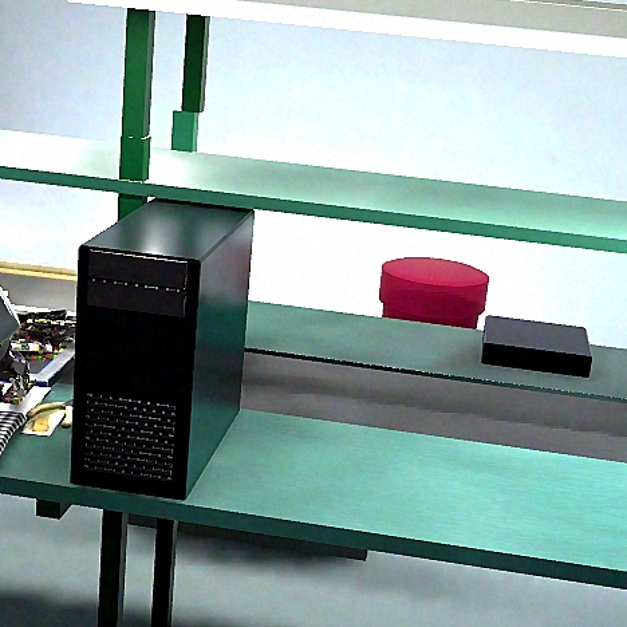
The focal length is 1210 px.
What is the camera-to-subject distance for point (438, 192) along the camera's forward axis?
7.784 feet

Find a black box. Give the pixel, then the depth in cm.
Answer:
[515, 342], 272.5 cm

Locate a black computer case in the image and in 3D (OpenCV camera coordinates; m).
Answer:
(174, 255), at (-0.207, -0.087, 1.814)

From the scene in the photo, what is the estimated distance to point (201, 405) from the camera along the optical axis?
1939mm

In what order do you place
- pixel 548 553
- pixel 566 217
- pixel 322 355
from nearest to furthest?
pixel 548 553
pixel 566 217
pixel 322 355

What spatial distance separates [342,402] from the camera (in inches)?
95.38

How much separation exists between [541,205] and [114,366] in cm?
92.5

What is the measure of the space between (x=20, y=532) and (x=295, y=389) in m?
1.263

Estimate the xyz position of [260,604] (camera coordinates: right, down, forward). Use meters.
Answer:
(-0.135, 0.746, 3.105)

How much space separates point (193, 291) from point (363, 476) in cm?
47.8

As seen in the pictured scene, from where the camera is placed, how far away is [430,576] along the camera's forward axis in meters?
3.330

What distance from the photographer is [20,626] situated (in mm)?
2908

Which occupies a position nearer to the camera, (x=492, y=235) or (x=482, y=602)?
(x=492, y=235)

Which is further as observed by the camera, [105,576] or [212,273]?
[105,576]

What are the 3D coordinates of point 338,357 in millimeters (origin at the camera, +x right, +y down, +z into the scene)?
(54, 96, 2670)

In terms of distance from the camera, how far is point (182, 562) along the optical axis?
328.4 cm

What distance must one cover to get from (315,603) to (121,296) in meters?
1.549

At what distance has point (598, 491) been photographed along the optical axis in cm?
209.2

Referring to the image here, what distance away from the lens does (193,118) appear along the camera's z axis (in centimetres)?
256.3
